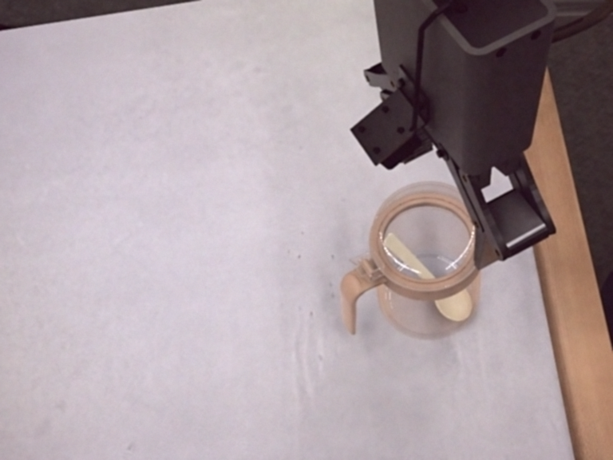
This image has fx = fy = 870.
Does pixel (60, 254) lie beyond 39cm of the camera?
yes
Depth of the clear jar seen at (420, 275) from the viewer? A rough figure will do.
~58cm
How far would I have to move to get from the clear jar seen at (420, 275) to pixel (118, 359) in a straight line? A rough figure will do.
~27cm
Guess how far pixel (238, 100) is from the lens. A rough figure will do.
~81cm
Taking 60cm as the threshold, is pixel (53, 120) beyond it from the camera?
yes
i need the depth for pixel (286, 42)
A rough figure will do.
~84cm
